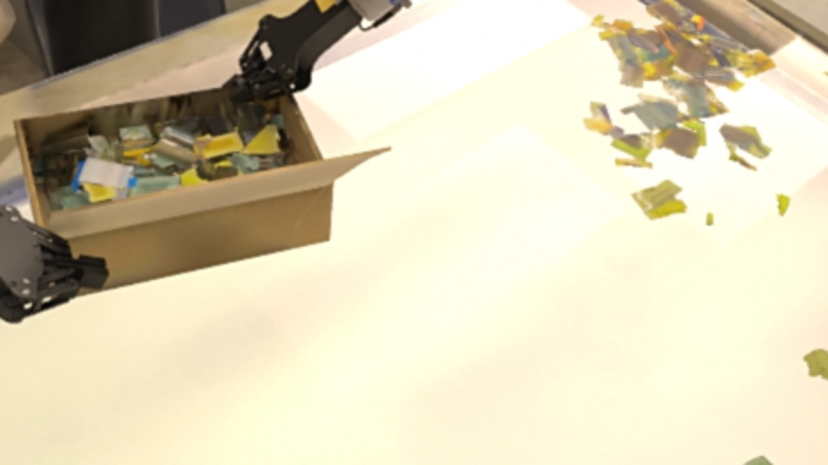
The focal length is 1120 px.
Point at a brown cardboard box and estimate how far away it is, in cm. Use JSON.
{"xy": [203, 226], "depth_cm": 94.0}
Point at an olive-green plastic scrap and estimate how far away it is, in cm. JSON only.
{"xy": [823, 360], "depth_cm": 99.5}
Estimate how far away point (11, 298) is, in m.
0.757
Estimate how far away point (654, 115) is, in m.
1.204
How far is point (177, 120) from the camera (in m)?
1.034
